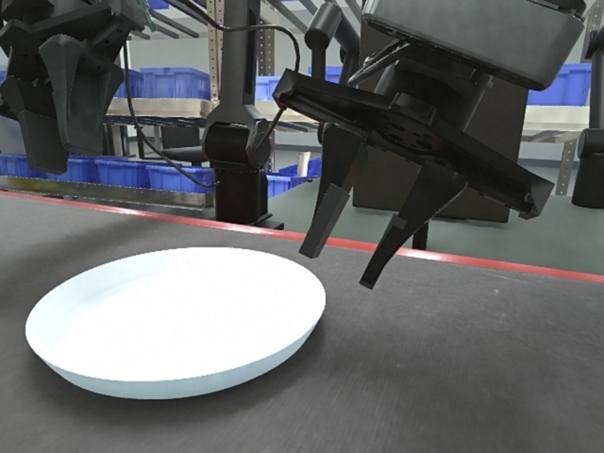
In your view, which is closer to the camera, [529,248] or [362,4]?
[529,248]

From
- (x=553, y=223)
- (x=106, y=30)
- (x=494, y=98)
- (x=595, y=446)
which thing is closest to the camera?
(x=595, y=446)

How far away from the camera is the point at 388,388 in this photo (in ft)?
0.78

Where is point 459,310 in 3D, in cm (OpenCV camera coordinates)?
(12.2, 6.5, 32.7)

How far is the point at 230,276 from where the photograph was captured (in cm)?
37.3

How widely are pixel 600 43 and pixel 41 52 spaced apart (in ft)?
3.67

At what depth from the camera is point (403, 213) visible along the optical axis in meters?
0.23

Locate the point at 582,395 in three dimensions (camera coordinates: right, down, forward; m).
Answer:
(0.155, 0.093, 0.233)

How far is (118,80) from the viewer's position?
32.3 cm

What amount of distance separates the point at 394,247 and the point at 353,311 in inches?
4.31

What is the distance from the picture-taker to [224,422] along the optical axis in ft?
0.69

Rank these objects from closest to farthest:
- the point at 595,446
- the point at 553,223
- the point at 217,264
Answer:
the point at 595,446
the point at 217,264
the point at 553,223

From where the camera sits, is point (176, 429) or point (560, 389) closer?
point (176, 429)

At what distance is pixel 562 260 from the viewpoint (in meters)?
0.61

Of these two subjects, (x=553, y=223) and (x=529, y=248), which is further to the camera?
(x=553, y=223)

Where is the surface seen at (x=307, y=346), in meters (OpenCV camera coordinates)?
(0.003, 0.078, 0.275)

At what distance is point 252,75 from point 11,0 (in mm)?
367

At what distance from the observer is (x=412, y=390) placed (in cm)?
23.6

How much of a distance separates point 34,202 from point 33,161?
37.6 centimetres

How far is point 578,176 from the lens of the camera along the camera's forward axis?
0.92 metres

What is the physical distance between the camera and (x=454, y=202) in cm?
78.4

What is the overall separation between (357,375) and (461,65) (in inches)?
6.96

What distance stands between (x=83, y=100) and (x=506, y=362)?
33.8 centimetres
